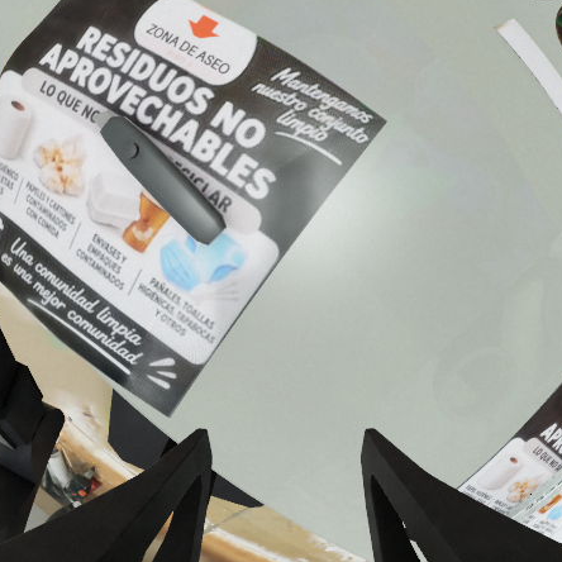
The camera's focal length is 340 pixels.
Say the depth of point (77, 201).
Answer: approx. 241 mm
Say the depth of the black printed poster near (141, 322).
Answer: approx. 262 mm
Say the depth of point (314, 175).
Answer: approx. 228 mm
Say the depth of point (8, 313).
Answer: approx. 1168 mm
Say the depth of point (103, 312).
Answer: approx. 262 mm
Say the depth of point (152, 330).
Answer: approx. 263 mm
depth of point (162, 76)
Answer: approx. 214 mm
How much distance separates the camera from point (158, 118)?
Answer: approx. 223 mm
